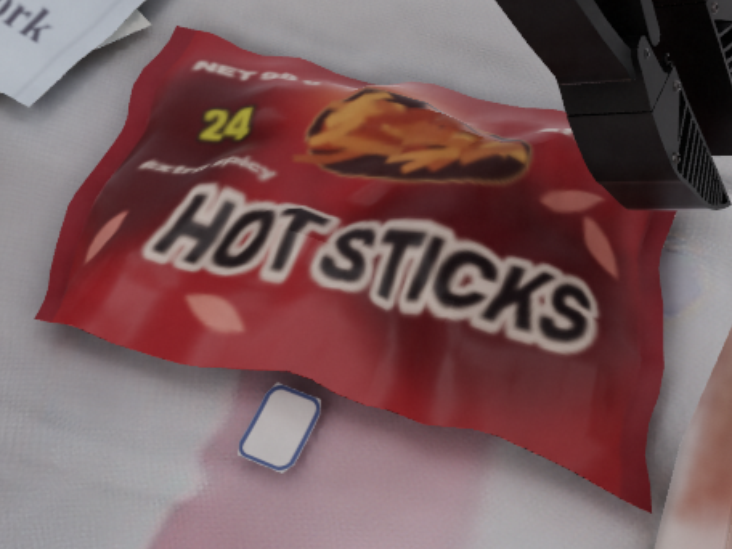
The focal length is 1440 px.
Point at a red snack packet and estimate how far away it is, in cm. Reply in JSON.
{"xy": [341, 225], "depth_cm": 49.4}
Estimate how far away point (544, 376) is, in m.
0.459
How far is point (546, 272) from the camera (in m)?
0.475
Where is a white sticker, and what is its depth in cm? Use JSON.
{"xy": [275, 416], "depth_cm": 48.2}
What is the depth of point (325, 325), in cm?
47.8
